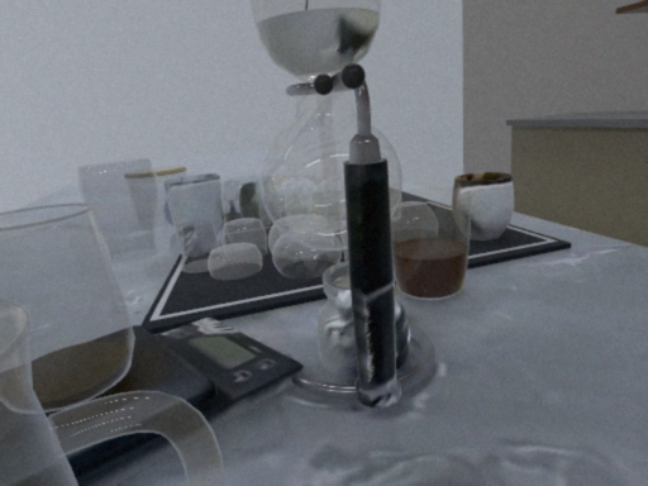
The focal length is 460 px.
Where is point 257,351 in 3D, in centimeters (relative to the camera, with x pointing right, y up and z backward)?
(-4.7, -7.7, -32.6)

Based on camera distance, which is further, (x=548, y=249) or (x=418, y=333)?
(x=548, y=249)

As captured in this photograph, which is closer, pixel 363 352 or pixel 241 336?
pixel 363 352

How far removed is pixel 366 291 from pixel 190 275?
32.3 cm

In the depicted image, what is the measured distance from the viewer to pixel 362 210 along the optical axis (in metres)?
0.235

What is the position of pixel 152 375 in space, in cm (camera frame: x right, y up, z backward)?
(-10.3, -8.0, -27.7)

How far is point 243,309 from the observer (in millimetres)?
413

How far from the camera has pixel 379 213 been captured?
236mm

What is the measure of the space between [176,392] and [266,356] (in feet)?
0.246

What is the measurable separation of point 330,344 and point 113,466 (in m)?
0.139

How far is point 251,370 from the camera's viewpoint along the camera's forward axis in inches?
11.86

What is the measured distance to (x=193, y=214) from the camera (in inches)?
22.53

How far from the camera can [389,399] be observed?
0.267m

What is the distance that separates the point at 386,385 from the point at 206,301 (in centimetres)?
22.8

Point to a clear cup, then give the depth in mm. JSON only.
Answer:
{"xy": [199, 251], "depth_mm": 525}

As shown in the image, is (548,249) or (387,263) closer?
(387,263)

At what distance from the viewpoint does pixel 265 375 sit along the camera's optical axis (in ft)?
0.964

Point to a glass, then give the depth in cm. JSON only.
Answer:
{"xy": [227, 266], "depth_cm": 48.7}

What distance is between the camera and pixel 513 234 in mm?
558
